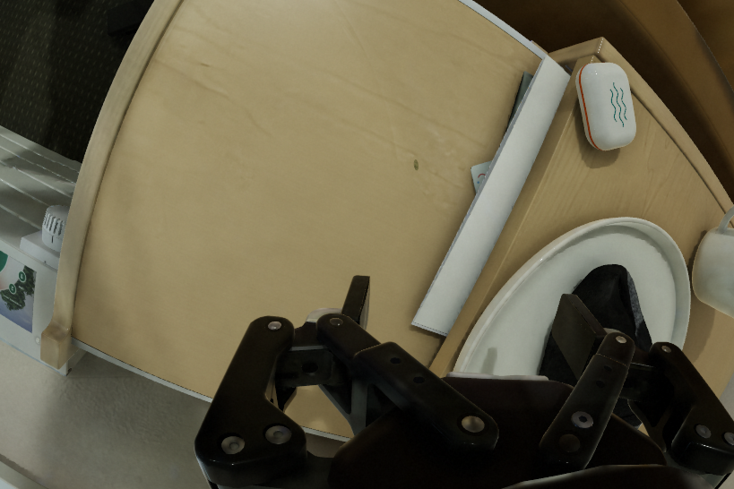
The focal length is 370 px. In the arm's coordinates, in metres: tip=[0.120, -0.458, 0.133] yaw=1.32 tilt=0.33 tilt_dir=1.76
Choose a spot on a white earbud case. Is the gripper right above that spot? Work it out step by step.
White earbud case: at (609, 94)
Spot straight below the gripper: (409, 251)
Gap right in the picture ≈ 0.105 m
Gap up in the picture ≈ 0.121 m
Picture right, in the arm's axes = (cos(yaw), sin(yaw)) = (cos(1.32), sin(1.32)) = (0.248, 0.969)
Picture up, in the arm's axes = (-sin(yaw), cos(yaw)) = (-0.969, 0.248)
Move = gap right × picture right + gap up × picture up = 0.105 × (0.248, 0.969) + 0.121 × (-0.969, 0.248) = (-0.091, 0.132) m
Target = tip + move = (0.120, -0.458) + (-0.091, 0.132) = (0.029, -0.326) m
Distance to move = √((-0.091)² + 0.132²) = 0.160 m
Lined up (within 0.02 m)? 0.160 ≥ 0.02, so no
